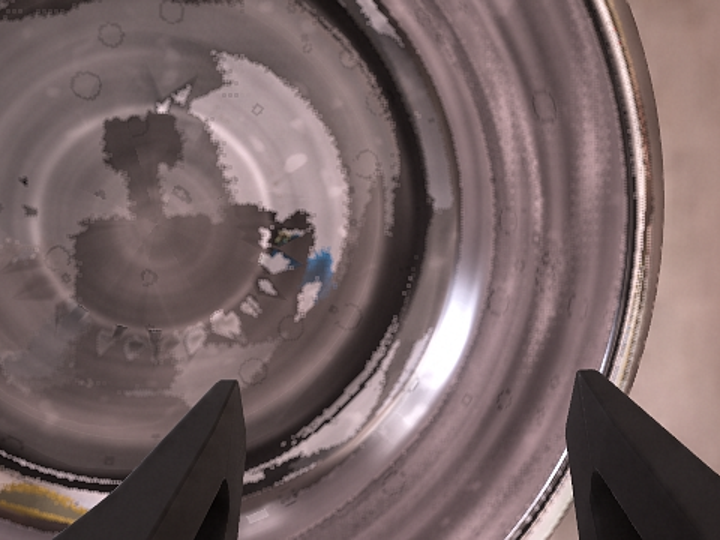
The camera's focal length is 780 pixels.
Question: Tell me the distance from the viewpoint to the surface at <33, 236>.
Answer: 7.3 inches

Question: Let me know the depth of the surface at <399, 138>.
Answer: 8.0 inches

Question: distance camera the surface at <224, 339>
Answer: 8.0 inches

Question: Work out how far the surface at <149, 461> is from the camera's viewpoint.
Answer: 3.7 inches

Question: Between the surface at <260, 431> and the surface at <534, 338>, what's the distance?
Answer: 3.0 inches

Question: what depth is the surface at <414, 260> at
Answer: 8.2 inches

Question: Range to the surface at <534, 338>?
Answer: 7.3 inches

